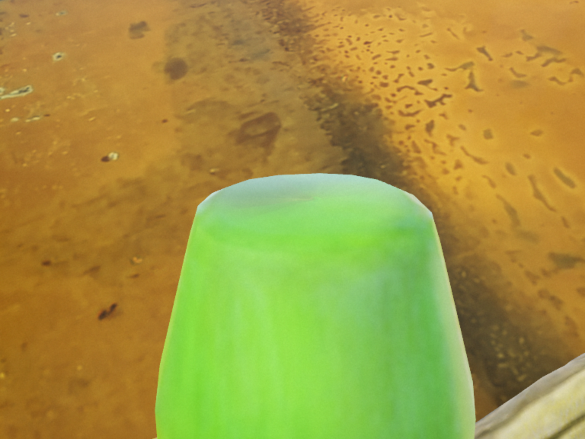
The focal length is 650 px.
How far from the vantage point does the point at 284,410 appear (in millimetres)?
55

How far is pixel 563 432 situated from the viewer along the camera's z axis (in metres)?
0.168

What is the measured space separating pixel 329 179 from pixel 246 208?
0.013m

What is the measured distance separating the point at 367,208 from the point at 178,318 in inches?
0.82

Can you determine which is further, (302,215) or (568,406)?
(568,406)

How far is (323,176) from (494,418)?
12.9cm

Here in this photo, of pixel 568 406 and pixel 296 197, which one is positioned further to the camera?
pixel 568 406

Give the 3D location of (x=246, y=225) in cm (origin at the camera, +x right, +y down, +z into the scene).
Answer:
(-0.4, 0.1, 5.7)

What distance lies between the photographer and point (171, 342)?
63 mm

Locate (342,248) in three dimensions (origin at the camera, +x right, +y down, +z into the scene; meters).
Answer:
(0.004, 0.002, 0.054)

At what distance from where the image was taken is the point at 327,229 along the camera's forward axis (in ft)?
0.185

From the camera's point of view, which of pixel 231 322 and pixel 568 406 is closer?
pixel 231 322

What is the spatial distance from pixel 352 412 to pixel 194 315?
1.6 cm

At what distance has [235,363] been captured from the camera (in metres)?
0.055

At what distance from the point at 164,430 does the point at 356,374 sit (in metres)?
0.020

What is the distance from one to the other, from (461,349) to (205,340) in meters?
0.025

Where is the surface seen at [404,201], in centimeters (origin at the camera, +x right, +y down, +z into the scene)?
(1.1, -0.2, 6.3)

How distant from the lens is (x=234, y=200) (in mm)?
64

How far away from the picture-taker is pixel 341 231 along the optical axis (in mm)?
56

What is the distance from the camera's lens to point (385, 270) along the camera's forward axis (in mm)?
55

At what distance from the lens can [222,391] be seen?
0.056 m
